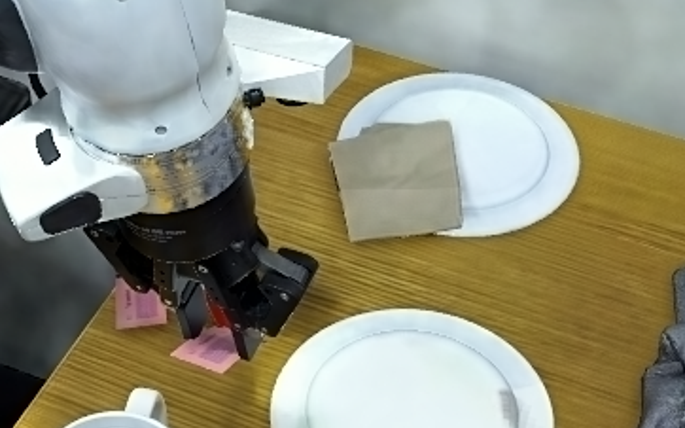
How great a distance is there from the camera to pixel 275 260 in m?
0.888

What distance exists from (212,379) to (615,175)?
0.368 m

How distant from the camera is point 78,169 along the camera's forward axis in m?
0.794

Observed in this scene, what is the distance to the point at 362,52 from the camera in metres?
1.397

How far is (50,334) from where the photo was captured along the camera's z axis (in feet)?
6.334

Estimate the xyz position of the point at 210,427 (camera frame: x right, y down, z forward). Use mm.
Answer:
(-88, 143, 1110)

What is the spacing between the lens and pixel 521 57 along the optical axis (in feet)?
4.577

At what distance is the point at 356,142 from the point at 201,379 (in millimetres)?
255

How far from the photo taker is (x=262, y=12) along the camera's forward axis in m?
1.475

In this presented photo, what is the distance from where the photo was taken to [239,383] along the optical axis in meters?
1.137

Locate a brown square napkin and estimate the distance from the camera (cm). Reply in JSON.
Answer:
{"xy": [402, 190], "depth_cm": 125.7}

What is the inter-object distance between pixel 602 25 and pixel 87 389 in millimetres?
513

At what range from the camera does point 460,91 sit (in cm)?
134.7

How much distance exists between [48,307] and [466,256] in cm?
79.7

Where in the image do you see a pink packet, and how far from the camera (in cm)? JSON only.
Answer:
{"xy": [214, 349], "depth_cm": 97.3}

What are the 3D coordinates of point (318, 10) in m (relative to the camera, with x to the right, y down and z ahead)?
(-0.021, -0.177, 1.448)
